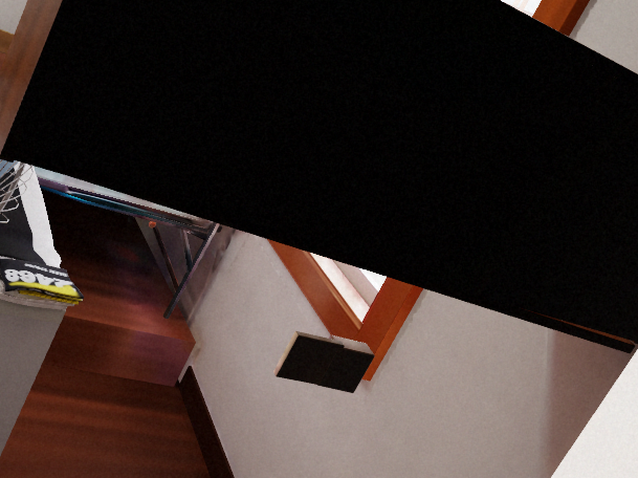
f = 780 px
the folded black shirt at [53, 279] camera distance: 6 ft
